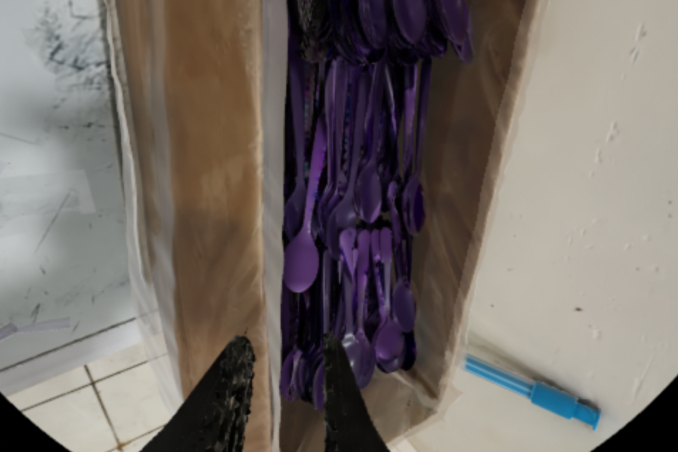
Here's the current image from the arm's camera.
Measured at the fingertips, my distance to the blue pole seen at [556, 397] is 41.8 cm.
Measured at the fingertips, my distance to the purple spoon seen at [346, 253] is 21.7 cm.
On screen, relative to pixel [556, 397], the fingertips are higher.
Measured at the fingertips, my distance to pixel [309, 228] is 21.4 cm.
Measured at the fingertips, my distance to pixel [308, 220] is 21.4 cm.
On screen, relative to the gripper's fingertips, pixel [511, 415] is lower.
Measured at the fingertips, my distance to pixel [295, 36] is 23.0 cm.
